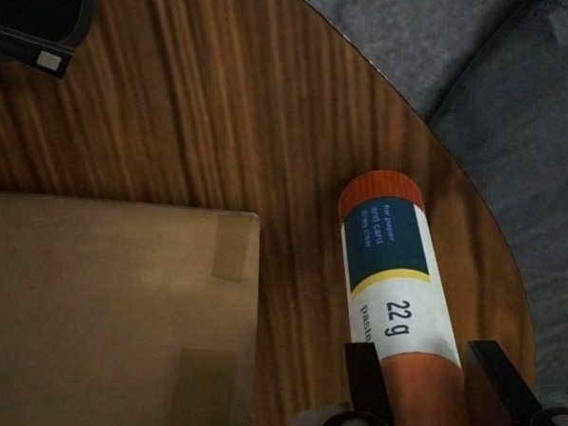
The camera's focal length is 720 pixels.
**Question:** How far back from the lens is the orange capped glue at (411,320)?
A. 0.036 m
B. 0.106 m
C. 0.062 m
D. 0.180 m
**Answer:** D

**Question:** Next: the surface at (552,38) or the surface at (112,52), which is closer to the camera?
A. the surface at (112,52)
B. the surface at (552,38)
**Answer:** A

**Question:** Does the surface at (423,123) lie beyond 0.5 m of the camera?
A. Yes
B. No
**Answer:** B

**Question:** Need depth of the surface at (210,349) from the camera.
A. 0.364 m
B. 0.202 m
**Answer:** B

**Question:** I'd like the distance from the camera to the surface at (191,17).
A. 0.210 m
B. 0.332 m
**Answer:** A

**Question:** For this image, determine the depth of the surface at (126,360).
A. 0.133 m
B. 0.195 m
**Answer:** B

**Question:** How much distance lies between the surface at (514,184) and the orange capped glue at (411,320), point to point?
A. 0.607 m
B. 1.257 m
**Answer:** A

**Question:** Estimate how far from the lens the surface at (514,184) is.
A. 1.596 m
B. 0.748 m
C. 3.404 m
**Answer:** B

